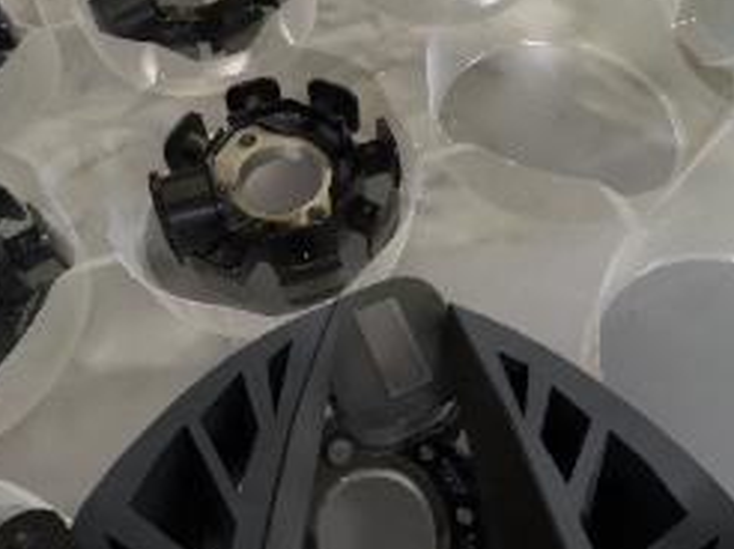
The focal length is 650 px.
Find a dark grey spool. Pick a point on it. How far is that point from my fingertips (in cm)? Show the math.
Where the fingertips would meet: at (390, 352), depth: about 12.9 cm
Dark grey spool: at (374, 410), depth: about 11.7 cm
Forward = object depth - fingertip depth = 11.7 - 12.9 = -1.2 cm
Right of the fingertips: about -0.3 cm
Down from the fingertips: about 0.8 cm
Straight-line distance = sqrt(forward^2 + right^2 + down^2) = sqrt((-1.2)^2 + (-0.3)^2 + 0.8^2) = 1.5 cm
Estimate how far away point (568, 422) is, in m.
0.093
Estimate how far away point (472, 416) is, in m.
0.107
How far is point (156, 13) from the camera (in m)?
0.266
